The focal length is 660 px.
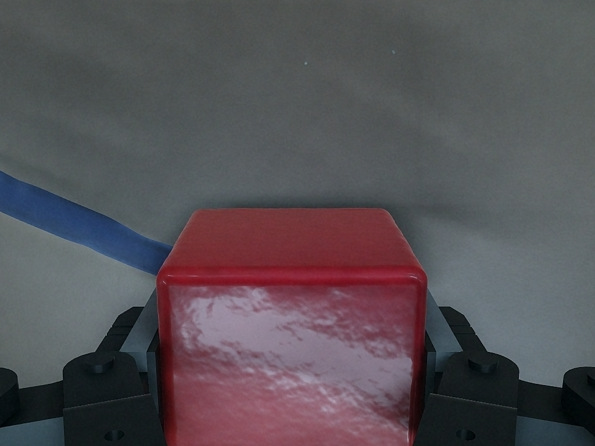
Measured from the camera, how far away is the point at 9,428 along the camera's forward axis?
0.105 meters

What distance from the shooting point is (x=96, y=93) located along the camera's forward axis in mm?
163

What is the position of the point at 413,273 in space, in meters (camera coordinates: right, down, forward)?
(0.021, 0.009, 0.118)

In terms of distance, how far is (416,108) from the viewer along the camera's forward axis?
0.164 m

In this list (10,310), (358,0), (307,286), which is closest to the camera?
(307,286)

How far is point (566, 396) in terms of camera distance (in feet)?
0.353

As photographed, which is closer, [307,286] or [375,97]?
[307,286]

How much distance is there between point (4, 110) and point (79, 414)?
10.2cm

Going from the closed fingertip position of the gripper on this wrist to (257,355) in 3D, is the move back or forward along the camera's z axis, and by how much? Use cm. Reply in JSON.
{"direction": "back", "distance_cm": 3.4}

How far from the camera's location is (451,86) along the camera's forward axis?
0.163m

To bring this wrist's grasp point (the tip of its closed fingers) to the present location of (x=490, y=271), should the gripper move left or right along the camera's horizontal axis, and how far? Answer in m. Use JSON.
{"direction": "right", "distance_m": 0.052}

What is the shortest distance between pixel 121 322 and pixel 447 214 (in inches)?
3.35

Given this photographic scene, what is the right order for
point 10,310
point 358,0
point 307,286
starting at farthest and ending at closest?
point 10,310 → point 358,0 → point 307,286

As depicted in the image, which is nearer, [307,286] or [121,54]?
[307,286]

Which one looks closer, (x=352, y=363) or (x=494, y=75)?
(x=352, y=363)

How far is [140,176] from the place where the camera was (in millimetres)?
169

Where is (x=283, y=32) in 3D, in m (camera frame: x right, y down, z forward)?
(-0.003, -0.046, 0.160)

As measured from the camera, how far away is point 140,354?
0.396 ft

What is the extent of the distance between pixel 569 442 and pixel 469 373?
1.8cm

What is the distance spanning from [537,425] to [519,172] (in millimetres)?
79

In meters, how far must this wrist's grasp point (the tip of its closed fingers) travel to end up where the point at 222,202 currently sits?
0.039

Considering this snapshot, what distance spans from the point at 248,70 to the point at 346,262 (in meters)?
0.064

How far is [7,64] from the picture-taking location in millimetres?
162

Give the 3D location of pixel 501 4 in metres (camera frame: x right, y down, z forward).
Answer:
(0.049, -0.052, 0.158)

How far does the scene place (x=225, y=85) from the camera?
0.535 feet

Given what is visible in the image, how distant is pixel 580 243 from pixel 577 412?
7.9 centimetres

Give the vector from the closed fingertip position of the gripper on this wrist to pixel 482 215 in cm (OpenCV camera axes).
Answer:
(4.9, -2.7, 1.6)
